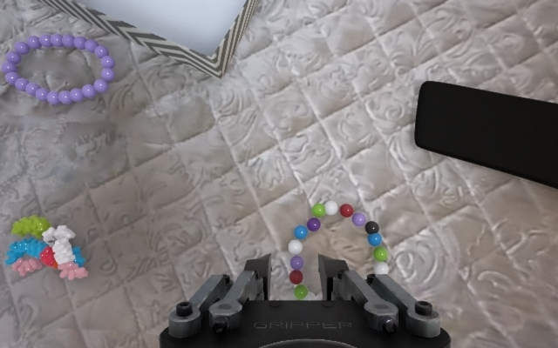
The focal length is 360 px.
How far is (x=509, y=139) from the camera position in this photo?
24.1 centimetres

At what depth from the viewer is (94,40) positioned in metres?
0.27

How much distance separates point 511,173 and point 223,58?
0.21 m

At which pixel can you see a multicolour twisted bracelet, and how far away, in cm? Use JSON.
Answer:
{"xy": [66, 259], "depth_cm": 23.0}

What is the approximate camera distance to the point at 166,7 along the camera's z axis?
274 millimetres

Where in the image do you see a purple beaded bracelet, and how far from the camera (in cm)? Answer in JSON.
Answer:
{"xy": [24, 50], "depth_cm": 26.7}

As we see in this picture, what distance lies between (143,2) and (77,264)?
19.8 cm

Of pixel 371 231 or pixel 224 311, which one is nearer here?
pixel 224 311

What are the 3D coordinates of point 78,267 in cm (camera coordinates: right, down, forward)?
(-13.4, 6.3, 23.9)

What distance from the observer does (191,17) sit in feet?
0.89

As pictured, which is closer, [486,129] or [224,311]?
[224,311]

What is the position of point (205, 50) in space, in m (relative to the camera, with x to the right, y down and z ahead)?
(-0.055, -0.093, 0.268)

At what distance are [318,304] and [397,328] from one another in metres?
0.03

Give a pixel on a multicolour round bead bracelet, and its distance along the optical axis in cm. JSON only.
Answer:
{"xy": [302, 294], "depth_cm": 23.2}

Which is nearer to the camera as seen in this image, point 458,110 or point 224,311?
point 224,311

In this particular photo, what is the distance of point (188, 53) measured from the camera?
0.782 ft

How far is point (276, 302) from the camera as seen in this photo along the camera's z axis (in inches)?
5.42

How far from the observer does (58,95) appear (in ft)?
0.85

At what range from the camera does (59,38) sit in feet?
0.87

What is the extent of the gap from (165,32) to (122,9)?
3.9 cm
